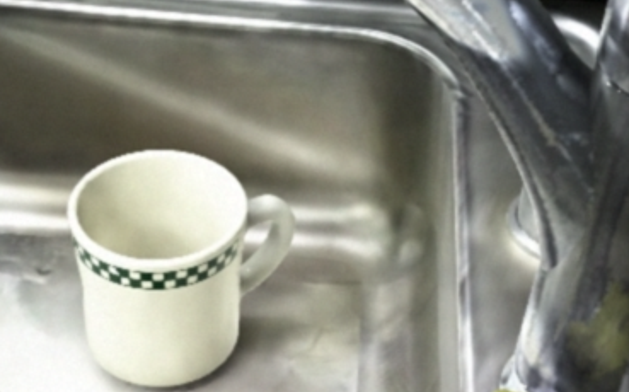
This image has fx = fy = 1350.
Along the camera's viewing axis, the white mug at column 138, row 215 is 66.8 cm out.
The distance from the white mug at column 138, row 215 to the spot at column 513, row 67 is 31.3 cm.
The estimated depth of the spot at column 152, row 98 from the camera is 70.5 cm.
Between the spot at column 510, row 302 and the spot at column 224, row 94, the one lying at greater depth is the spot at column 224, row 94.
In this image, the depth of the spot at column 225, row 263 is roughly 61.3 cm.
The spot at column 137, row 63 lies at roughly 69.1 cm from the camera.
